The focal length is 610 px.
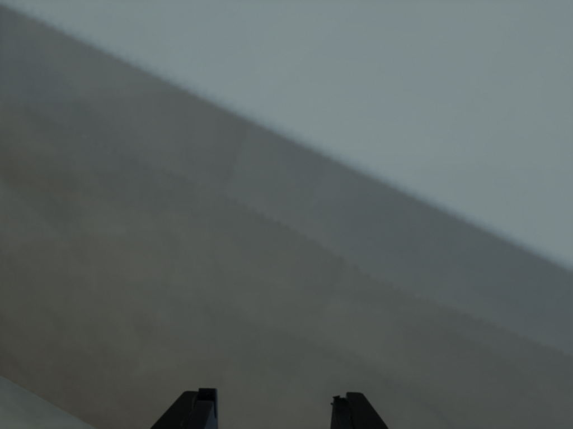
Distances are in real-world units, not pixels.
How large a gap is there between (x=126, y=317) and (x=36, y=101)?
0.07 metres

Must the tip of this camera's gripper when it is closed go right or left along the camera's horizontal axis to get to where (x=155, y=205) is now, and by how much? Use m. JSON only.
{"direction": "left", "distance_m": 0.026}

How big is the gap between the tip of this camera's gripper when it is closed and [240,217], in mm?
42

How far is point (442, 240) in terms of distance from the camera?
0.10 m

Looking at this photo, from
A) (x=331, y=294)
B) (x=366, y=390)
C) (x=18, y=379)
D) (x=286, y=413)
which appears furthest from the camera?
(x=18, y=379)

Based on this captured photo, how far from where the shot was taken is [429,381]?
135mm

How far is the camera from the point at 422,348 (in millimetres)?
128

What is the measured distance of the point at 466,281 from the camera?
0.11 metres

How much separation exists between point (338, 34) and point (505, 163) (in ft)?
0.14

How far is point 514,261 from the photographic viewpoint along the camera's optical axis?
0.331ft

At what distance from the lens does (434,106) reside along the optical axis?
115 mm

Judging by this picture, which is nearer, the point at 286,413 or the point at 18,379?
the point at 286,413

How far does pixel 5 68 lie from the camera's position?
0.402 feet

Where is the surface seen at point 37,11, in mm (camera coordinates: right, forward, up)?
(-44, 110, 36)

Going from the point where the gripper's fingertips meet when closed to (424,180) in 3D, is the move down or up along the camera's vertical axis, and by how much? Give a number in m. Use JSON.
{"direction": "up", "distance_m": 0.039}

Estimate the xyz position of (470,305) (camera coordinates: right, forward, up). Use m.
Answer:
(0.034, 0.113, -0.017)

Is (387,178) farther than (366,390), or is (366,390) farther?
(366,390)

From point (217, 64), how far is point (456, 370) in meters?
0.08

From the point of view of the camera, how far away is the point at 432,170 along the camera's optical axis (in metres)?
0.10

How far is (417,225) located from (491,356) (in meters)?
0.04

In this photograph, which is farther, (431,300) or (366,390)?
(366,390)

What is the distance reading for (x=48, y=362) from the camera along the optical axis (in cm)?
23.3

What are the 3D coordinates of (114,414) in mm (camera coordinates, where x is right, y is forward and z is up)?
(-68, 242, -79)

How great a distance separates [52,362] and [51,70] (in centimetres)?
14.8

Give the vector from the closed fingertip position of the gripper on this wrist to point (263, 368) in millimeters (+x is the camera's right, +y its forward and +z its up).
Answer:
(-4, 65, -8)

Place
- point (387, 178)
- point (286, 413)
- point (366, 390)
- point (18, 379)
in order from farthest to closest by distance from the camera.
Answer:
point (18, 379)
point (286, 413)
point (366, 390)
point (387, 178)

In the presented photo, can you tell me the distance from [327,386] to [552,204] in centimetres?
7.7
